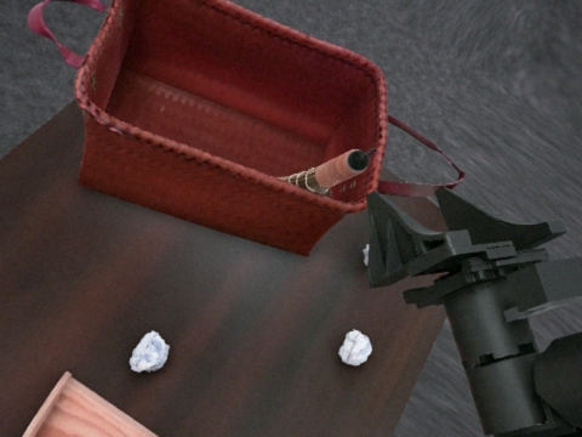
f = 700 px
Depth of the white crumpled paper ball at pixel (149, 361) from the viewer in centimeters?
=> 79.0 centimeters
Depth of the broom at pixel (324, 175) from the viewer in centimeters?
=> 75.3 centimeters
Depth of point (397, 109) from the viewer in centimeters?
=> 227.7 centimeters
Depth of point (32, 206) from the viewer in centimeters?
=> 87.3 centimeters
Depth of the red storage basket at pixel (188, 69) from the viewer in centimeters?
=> 100.8 centimeters
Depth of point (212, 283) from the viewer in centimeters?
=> 91.0 centimeters
